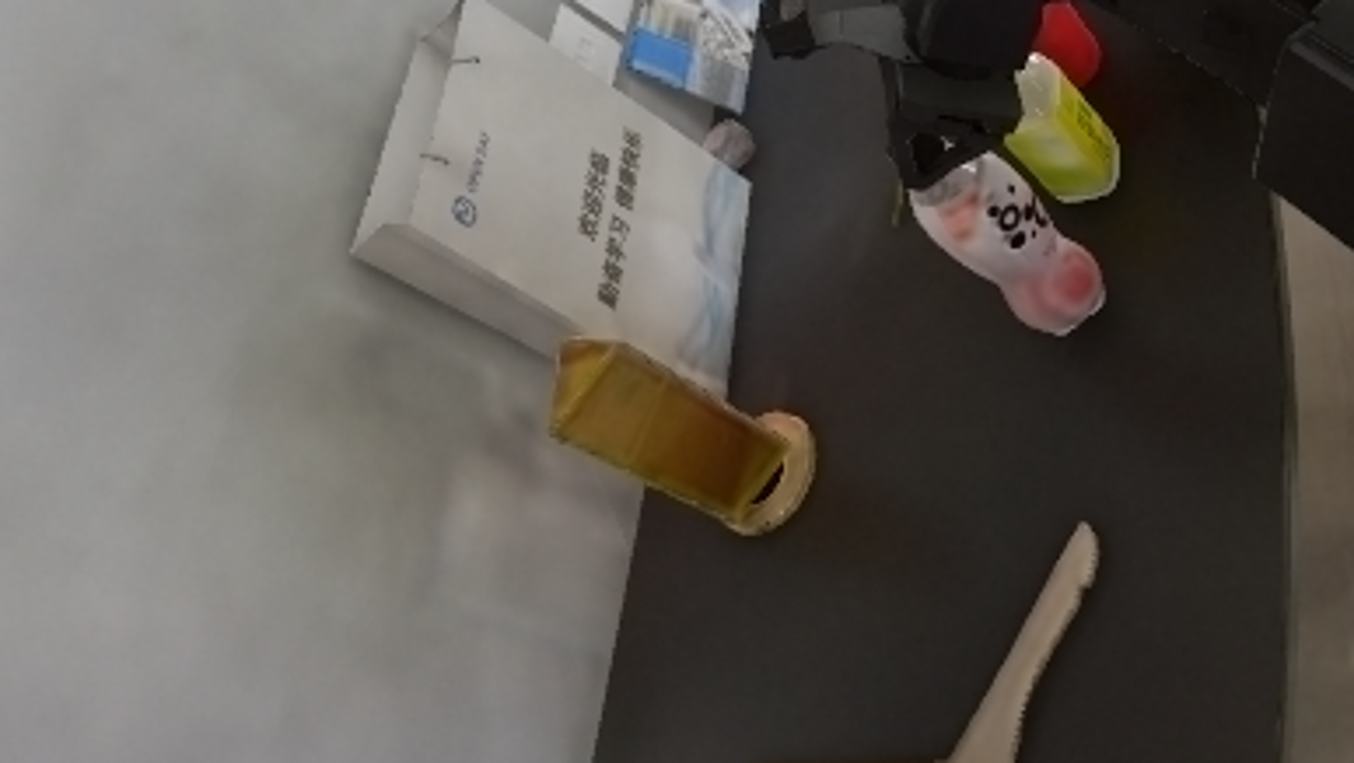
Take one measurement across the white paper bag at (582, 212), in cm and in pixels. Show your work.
Real size ≈ 35.6 cm
Edge pixels: (395, 115), (737, 292)
Size in pixels = √((737 - 395)² + (292 - 115)²) = 385 px
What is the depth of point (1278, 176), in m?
0.391
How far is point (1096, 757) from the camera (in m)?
0.621
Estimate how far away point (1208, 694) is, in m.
0.578
